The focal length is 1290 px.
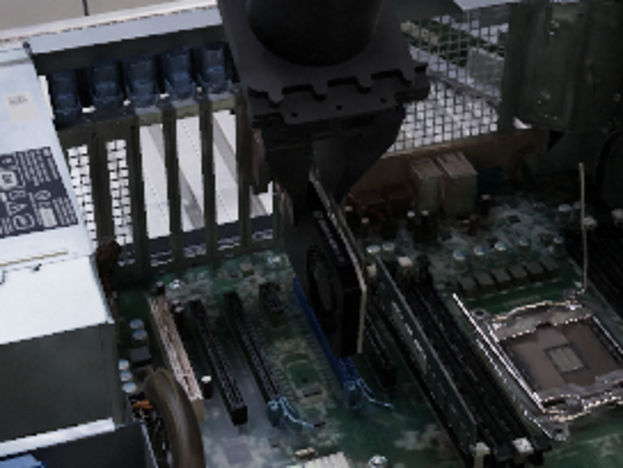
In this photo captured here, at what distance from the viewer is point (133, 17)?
3.466 feet

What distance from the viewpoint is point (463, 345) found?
692 mm

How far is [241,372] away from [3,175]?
18.1 centimetres

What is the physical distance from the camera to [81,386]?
1.677 ft

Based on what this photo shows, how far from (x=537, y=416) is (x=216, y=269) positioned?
0.685 feet

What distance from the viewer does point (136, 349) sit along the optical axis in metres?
0.694

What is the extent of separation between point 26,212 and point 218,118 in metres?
0.391

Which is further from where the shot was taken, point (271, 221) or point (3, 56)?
point (271, 221)

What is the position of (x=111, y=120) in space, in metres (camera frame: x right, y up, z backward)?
(-0.106, 0.060, -0.683)

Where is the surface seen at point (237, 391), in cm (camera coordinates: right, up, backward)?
(-3.8, -8.0, -65.7)

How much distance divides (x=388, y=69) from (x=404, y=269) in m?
0.197

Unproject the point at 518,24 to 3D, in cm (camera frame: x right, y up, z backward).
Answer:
(12.1, 12.2, -75.7)

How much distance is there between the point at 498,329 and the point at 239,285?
149mm

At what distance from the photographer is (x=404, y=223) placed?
788mm

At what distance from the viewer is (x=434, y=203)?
79.0 centimetres

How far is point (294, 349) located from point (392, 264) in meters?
0.078

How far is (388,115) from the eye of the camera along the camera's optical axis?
22.22 inches

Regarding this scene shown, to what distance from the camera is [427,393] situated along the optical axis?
0.664 meters

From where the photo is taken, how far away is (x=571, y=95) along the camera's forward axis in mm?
767
